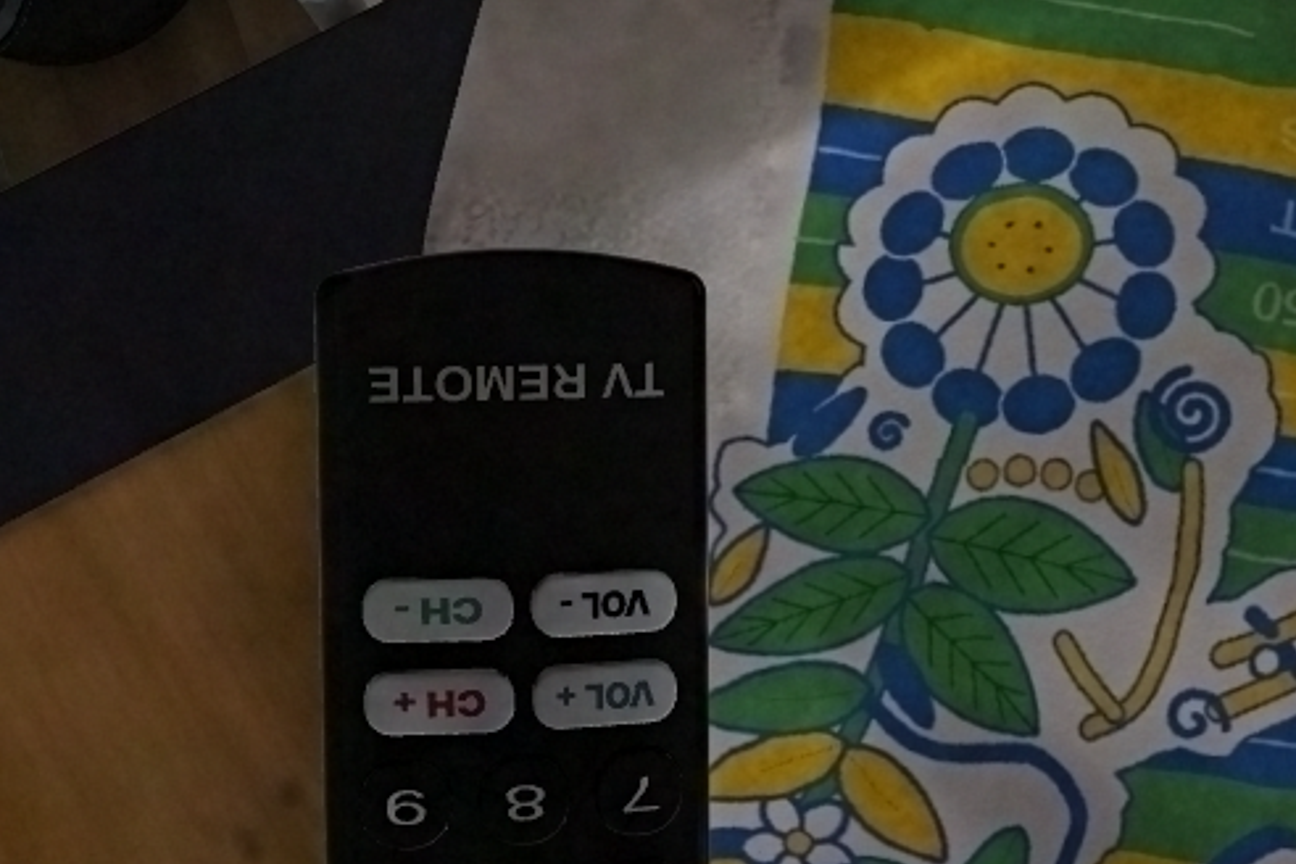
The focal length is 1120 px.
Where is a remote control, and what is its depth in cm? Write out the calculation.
Pixel: (543, 733)
Opposite edges: (321, 681), (708, 678)
Span in pixels = √((708 − 321)² + (681 − 678)²) = 387 px
Real span ≈ 3.7 cm
Distance = focal length × real span / span in pixels = 1120 × 3.7 / 387 = 10.7 cm
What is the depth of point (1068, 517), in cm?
16.8
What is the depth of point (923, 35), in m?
0.161
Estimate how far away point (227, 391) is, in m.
0.692
